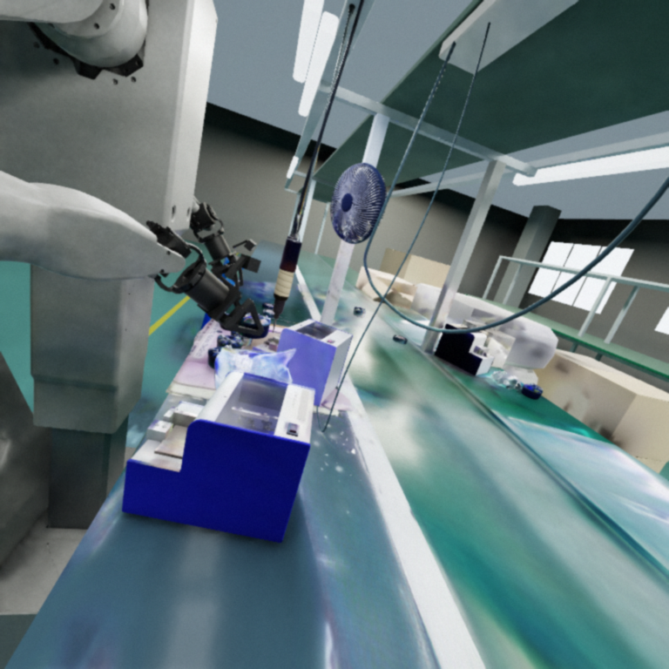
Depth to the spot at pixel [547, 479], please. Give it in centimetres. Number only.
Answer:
70
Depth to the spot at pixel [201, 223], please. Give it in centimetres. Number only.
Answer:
89
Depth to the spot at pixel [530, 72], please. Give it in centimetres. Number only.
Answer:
69
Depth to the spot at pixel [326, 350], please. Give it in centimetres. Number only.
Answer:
68
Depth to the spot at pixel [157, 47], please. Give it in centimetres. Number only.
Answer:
51
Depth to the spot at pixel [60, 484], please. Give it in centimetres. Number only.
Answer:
76
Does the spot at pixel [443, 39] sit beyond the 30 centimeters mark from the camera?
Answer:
Yes.
